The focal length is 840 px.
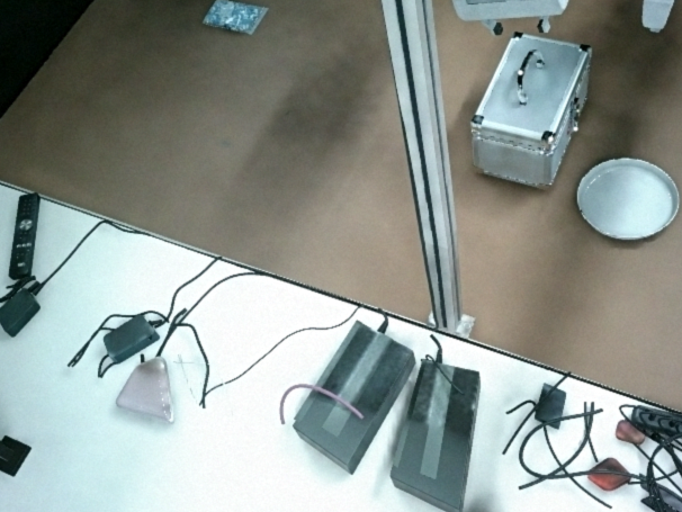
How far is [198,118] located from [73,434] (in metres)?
0.76

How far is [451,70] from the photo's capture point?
6.130 ft

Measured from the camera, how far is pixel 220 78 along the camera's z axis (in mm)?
1983

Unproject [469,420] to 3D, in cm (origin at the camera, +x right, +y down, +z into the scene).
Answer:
(21.3, 27.1, 138.9)

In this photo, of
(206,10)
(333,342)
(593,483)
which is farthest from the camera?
(206,10)

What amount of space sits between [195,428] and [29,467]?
31.7cm

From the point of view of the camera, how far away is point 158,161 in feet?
6.17

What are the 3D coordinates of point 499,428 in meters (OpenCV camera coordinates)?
(0.270, 0.294, 1.435)

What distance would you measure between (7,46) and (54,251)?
1.875ft

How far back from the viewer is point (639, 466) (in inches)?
53.62

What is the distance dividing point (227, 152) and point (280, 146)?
120mm

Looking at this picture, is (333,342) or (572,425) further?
(333,342)

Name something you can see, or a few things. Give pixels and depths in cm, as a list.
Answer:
- pale pink triangular block (138,394): 155.6 cm
- black remote control (30,221): 183.5 cm
- power supply (355,365): 147.9 cm
- silver case (512,133): 155.5 cm
- gray plate (642,185): 162.6 cm
- small adapter (546,407): 142.3 cm

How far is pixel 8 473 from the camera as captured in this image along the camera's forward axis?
5.046ft

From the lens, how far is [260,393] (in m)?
1.55

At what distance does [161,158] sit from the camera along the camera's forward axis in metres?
1.89

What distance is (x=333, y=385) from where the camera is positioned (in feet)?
4.81

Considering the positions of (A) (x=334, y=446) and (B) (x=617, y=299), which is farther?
(B) (x=617, y=299)
